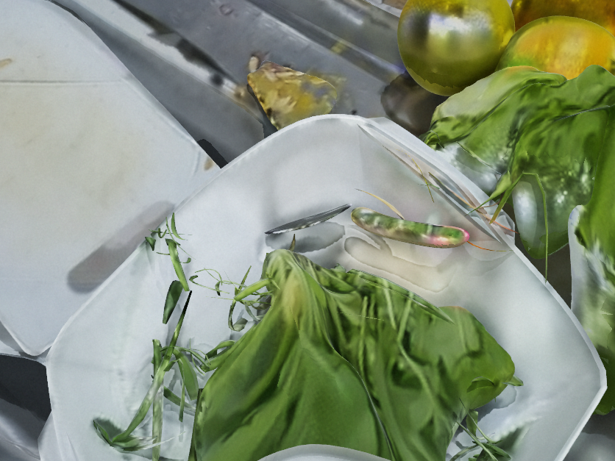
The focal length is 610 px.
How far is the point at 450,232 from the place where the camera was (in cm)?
35.5

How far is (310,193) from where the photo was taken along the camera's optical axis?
1.362 ft

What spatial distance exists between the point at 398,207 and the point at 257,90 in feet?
0.489

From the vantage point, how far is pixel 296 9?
19.56 inches

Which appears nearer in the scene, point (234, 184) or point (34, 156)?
point (234, 184)

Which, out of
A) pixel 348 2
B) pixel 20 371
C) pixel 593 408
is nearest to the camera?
pixel 593 408

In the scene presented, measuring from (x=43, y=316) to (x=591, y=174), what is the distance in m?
0.382

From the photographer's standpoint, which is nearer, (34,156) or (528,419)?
(528,419)

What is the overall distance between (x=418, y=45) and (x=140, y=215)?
24.7 centimetres

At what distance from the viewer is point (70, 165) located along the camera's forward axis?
50.1 centimetres

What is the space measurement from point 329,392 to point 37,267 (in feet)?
0.903

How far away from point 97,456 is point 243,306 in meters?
0.123

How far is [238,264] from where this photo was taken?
408 mm

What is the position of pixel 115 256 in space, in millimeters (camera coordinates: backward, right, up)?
(-470, -148, -20)

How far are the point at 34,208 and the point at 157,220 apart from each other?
101 millimetres

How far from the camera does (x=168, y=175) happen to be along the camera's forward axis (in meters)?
0.495

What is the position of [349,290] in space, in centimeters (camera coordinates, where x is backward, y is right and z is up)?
(-36.5, 2.5, -3.6)

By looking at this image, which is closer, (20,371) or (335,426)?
(335,426)

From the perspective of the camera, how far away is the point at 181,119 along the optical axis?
0.586 metres

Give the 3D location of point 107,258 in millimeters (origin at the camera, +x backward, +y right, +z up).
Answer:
(-470, -154, -22)

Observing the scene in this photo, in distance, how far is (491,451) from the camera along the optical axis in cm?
32.9

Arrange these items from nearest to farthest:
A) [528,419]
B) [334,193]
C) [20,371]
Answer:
[528,419] → [334,193] → [20,371]

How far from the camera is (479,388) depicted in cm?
33.4
